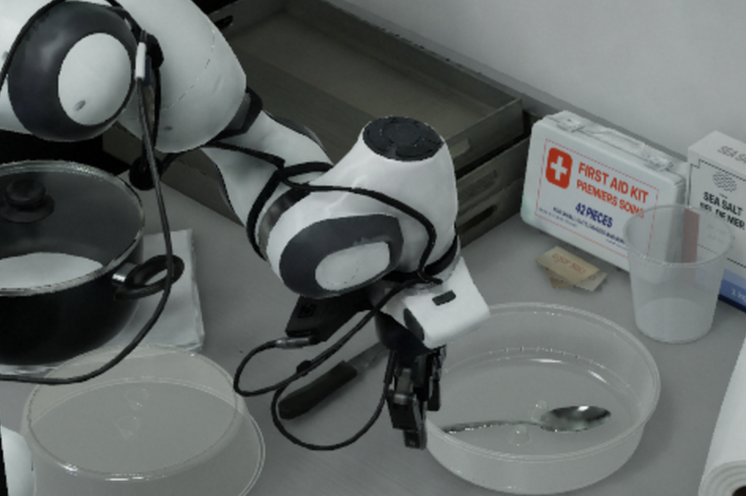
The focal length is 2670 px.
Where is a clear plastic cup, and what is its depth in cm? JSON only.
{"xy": [685, 292], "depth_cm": 274.9}
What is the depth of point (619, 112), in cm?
296.1
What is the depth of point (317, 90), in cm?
309.7
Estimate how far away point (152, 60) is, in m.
2.04
